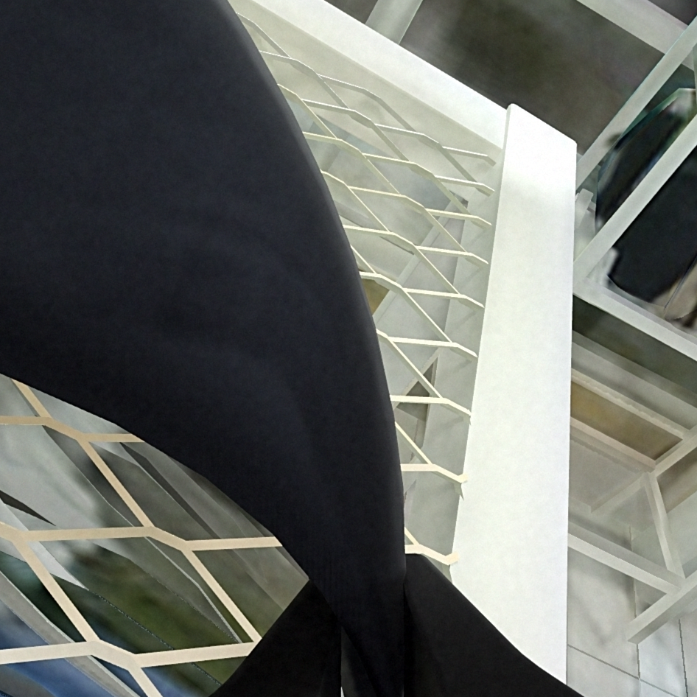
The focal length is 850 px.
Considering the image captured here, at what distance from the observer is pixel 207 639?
0.401 meters

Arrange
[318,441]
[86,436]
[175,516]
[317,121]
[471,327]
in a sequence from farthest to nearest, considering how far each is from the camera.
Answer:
[175,516] → [317,121] → [471,327] → [86,436] → [318,441]

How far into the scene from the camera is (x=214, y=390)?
5.7 centimetres

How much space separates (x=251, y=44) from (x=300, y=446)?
1.58 inches

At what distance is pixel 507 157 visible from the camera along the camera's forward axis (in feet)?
1.130

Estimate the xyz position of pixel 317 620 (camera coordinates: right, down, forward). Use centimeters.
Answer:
(-0.3, 2.5, 8.0)

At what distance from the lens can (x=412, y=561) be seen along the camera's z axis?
0.300ft

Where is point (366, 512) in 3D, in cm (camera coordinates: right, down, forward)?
(0.2, 1.4, 7.4)

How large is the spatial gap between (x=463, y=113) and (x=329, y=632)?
31.2cm

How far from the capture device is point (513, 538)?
0.212 m

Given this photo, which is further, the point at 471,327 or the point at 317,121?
the point at 317,121

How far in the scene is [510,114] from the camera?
373mm

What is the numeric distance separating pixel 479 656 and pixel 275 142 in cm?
4.5

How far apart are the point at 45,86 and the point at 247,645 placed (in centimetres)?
13.2

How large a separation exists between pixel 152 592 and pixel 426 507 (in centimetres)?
19.7

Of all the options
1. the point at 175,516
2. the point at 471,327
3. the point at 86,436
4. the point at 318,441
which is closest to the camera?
the point at 318,441

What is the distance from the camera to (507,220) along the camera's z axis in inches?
12.27

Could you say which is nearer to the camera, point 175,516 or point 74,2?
point 74,2

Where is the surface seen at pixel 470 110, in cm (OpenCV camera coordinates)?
(5.3, -10.3, 36.3)

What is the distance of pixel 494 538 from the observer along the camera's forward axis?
20.9cm

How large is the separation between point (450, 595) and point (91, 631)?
0.094 meters

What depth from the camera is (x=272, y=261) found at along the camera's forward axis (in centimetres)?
6.6
